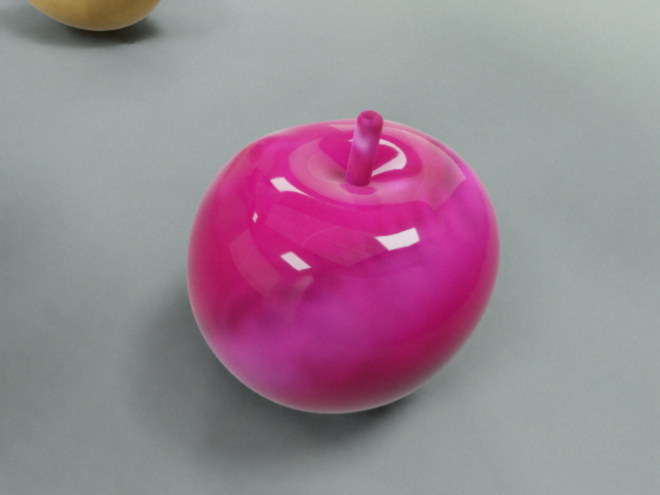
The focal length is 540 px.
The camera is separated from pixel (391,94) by 29.6 centimetres.
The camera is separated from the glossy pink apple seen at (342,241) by 10.8 centimetres.
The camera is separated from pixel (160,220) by 20.1 centimetres.
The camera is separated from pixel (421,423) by 15.5 centimetres.
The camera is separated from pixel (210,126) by 25.1 centimetres.
